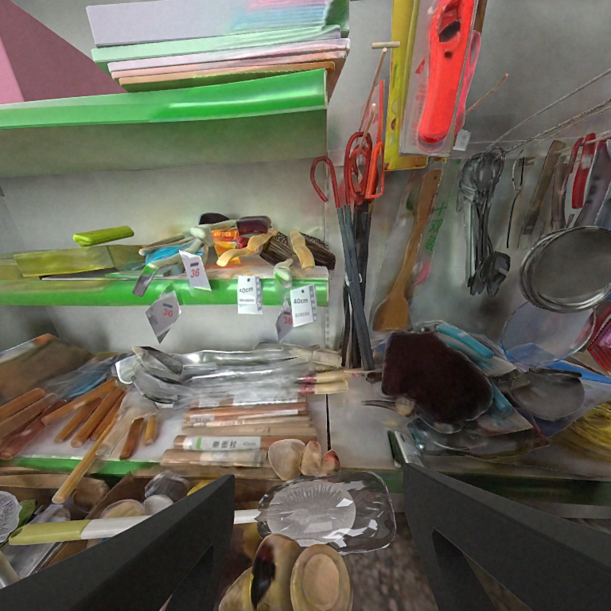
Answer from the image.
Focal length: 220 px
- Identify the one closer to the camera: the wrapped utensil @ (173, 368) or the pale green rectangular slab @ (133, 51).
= pale green rectangular slab
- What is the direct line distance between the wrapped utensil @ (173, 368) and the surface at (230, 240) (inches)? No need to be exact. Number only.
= 12
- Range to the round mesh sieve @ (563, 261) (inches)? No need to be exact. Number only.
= 17
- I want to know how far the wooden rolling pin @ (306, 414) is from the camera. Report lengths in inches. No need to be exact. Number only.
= 20
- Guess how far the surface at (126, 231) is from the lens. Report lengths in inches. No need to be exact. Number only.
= 16
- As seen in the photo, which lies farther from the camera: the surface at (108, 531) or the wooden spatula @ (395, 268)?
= wooden spatula @ (395, 268)
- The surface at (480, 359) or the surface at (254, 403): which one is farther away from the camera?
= surface at (254, 403)
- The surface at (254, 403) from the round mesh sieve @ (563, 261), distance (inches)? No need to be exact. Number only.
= 27
